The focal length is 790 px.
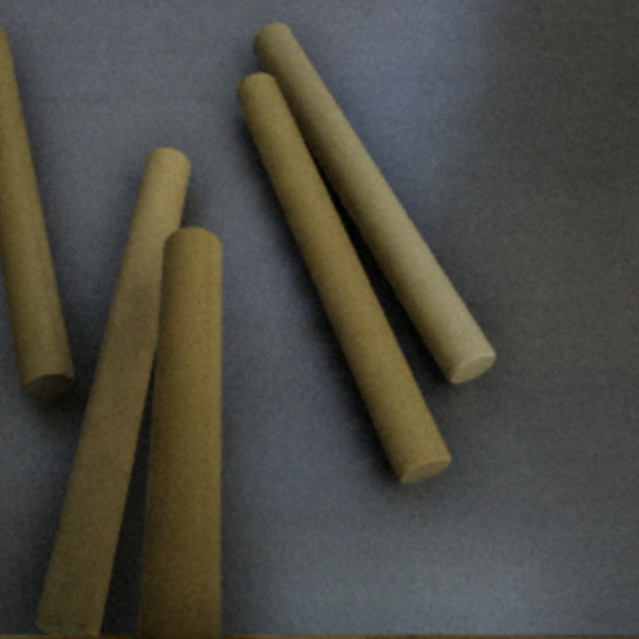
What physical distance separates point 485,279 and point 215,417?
0.075 metres

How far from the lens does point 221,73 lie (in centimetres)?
18.0

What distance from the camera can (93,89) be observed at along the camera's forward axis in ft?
0.568

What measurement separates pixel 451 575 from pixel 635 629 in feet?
0.091

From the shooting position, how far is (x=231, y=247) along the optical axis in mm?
154

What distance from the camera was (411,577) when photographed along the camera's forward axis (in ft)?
0.405

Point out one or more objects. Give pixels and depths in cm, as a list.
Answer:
- light wooden dowel (117, 399): 12.3 cm

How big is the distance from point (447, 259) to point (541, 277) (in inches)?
0.71

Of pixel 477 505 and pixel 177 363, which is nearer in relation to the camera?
pixel 177 363

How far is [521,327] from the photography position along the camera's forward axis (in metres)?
0.151

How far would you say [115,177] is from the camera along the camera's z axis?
16.0 centimetres

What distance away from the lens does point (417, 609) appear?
0.397ft

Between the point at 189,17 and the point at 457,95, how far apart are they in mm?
66

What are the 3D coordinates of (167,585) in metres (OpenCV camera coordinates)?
(-0.017, 0.029, 0.084)

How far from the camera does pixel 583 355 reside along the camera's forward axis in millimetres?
150

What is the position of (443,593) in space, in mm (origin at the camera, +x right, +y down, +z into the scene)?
(19, 42, 123)

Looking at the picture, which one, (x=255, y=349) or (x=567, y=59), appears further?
(x=567, y=59)
